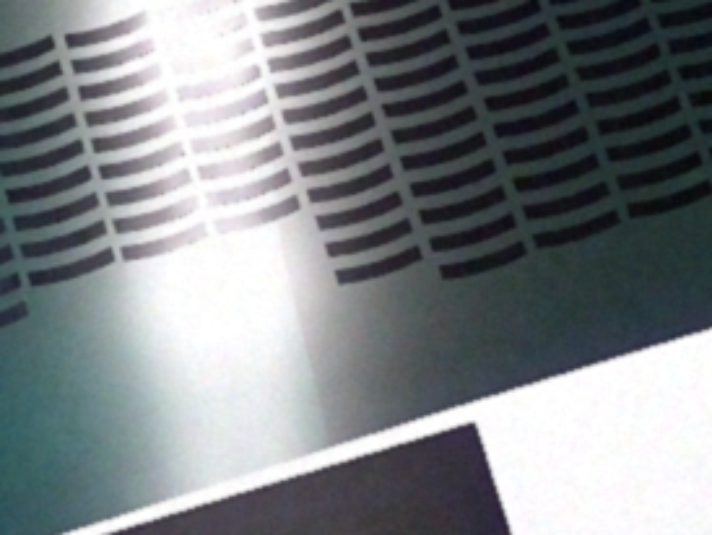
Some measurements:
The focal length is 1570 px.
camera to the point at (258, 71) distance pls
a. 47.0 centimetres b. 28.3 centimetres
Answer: b
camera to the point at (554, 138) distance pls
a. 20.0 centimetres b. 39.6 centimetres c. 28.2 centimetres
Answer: c
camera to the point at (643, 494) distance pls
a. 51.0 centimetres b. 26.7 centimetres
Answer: b
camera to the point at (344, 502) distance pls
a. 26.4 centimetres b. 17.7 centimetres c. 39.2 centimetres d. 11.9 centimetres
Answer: a
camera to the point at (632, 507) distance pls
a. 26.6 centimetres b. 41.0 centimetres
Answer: a
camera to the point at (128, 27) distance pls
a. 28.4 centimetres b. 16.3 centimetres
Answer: a
